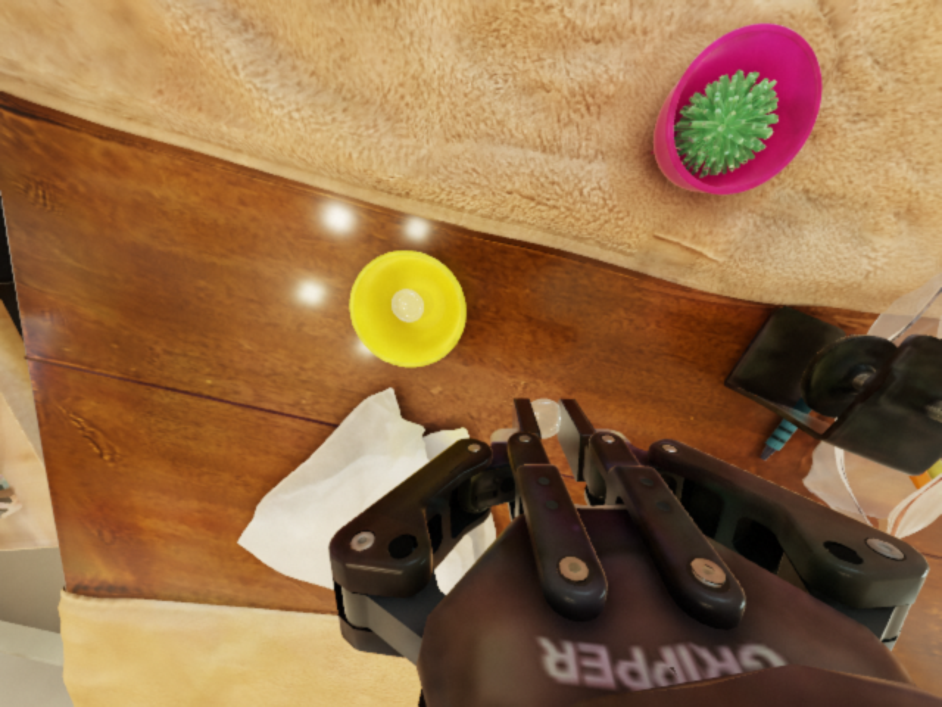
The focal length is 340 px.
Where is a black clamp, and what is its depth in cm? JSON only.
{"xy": [786, 367], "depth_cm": 20.6}
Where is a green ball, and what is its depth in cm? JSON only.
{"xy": [727, 130], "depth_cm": 14.2}
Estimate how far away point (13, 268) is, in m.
0.210
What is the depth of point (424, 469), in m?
0.104
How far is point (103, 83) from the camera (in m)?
0.167
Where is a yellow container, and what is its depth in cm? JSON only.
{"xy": [387, 335], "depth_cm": 19.9}
